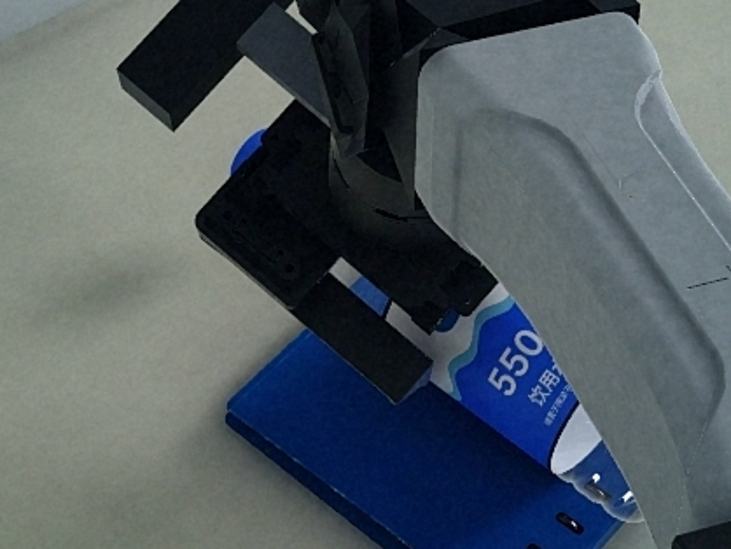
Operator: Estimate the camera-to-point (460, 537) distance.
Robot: 84.9 centimetres
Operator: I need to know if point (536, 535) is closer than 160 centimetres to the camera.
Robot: Yes
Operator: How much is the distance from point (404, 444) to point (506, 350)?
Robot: 6.7 centimetres
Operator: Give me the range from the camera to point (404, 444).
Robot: 87.4 centimetres
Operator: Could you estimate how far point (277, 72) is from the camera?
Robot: 75.5 centimetres
